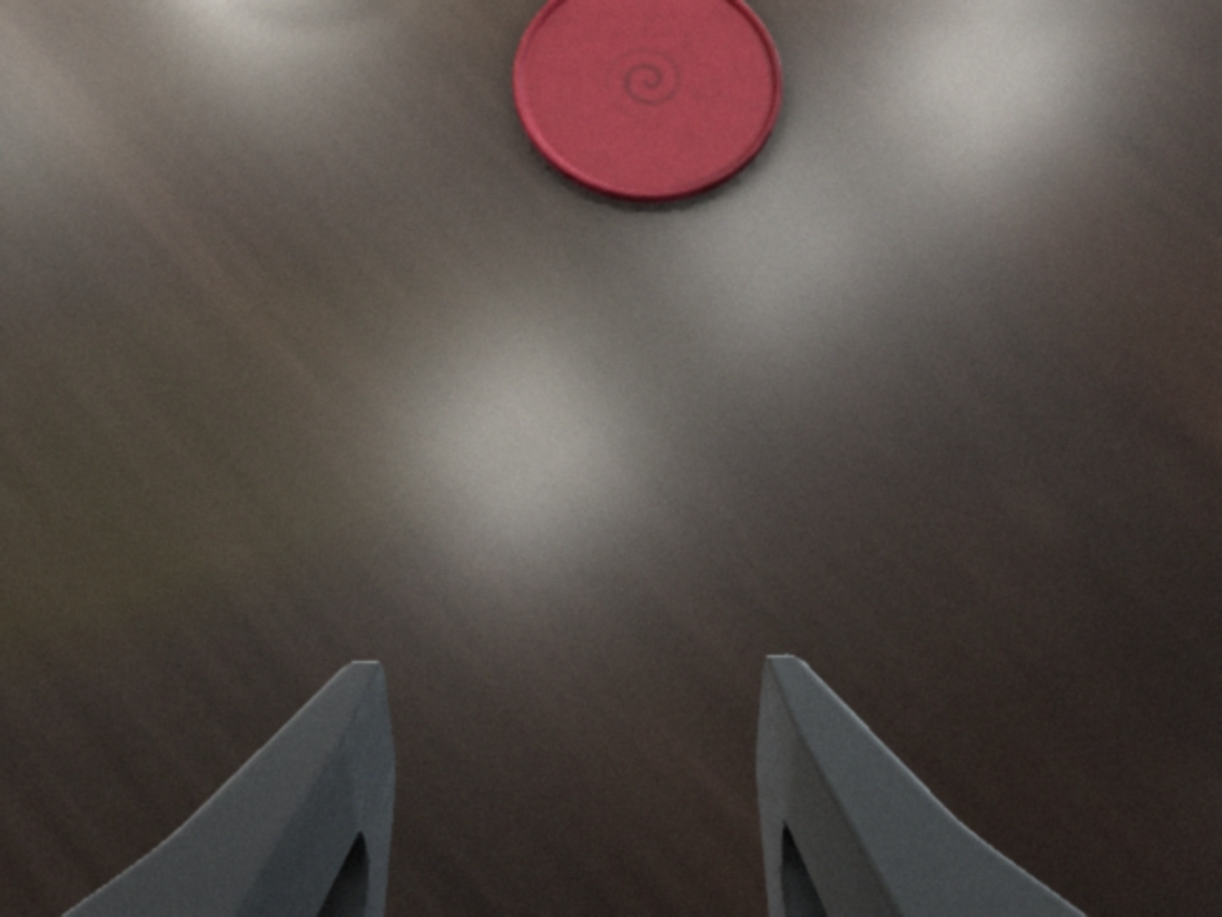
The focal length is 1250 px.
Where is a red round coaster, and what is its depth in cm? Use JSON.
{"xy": [653, 111], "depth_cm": 40.4}
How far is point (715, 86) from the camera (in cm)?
40.7
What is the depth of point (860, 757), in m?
0.09
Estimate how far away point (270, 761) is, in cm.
8.9
